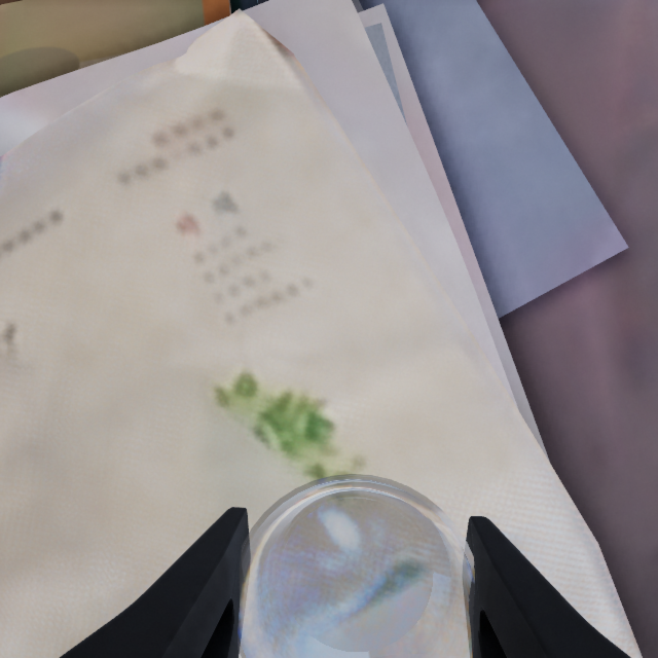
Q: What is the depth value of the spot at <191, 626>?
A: 0.074 m, roughly.
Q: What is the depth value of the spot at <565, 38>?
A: 0.216 m, roughly.
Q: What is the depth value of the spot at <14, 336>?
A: 0.199 m, roughly.
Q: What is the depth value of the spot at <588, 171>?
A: 0.213 m, roughly.
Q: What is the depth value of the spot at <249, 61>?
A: 0.196 m, roughly.
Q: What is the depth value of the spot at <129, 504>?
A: 0.194 m, roughly.
